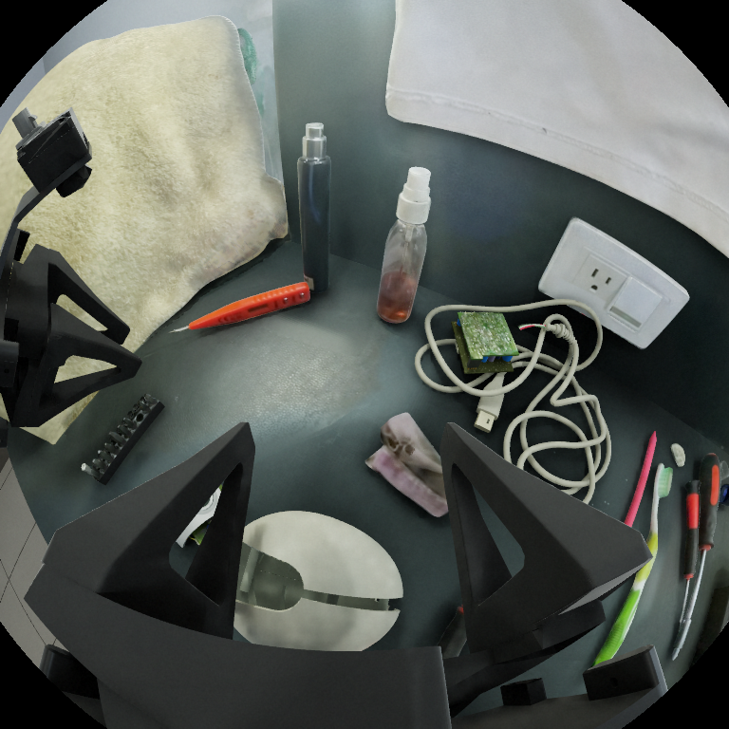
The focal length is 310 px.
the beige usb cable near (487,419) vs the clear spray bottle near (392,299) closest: The beige usb cable
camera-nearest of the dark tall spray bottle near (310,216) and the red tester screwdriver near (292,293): The dark tall spray bottle
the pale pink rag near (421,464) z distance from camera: 0.18 meters
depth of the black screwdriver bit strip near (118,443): 0.18 meters
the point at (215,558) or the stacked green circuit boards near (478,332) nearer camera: The point at (215,558)
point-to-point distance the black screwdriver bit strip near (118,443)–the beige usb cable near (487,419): 0.28 meters
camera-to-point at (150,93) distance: 0.14 meters
